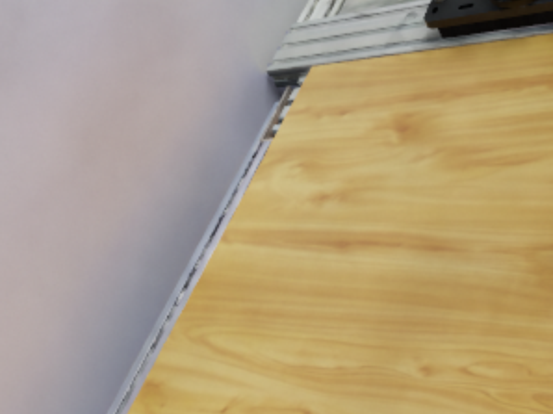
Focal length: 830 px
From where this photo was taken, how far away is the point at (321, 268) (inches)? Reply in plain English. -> Roughly 29.3 inches from the viewpoint.
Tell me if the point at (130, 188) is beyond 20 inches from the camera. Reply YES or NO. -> YES.
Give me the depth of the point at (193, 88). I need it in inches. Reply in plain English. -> About 35.9 inches from the camera.
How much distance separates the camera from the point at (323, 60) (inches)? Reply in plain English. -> Depth: 37.9 inches.
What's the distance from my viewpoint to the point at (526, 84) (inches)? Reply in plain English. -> 30.5 inches from the camera.
